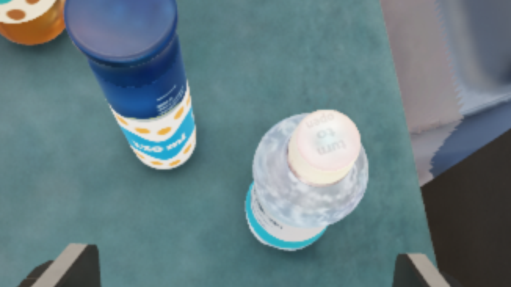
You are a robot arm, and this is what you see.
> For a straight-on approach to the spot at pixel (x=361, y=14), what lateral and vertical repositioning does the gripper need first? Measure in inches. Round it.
Right by 4 in; up by 3 in
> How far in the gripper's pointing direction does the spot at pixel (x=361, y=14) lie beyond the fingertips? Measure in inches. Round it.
12 in
